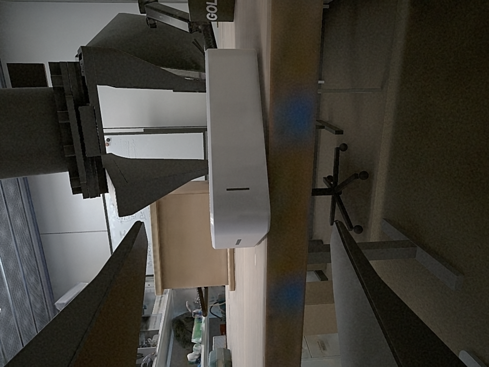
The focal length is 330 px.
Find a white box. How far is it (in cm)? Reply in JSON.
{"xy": [238, 212], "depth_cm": 14.4}
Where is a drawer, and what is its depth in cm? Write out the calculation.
Pixel: (203, 307)
Edges: (202, 290), (202, 315)
Size in the image = 315 - 290 = 25 px
True size ≈ 3.6 cm
Distance = focal length * true size / size in the image = 330 * 3.6 / 25 = 47.5 cm
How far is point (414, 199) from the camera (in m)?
1.47
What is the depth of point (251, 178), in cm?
14.8
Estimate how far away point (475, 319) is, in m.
1.14
